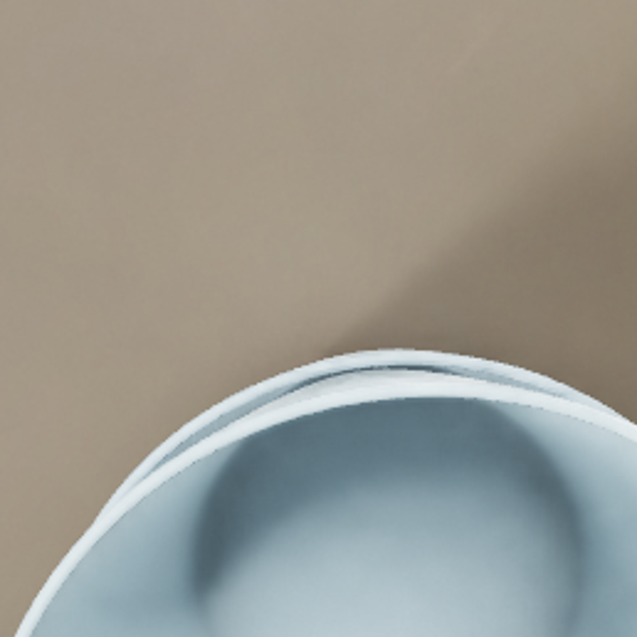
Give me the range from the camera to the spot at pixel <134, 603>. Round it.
15 cm
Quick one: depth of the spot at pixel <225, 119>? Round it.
21 cm
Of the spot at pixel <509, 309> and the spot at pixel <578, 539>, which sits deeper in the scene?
the spot at pixel <509, 309>
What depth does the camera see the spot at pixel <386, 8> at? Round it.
21 cm
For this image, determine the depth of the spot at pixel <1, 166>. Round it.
21 cm
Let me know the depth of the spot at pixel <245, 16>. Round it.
21 cm
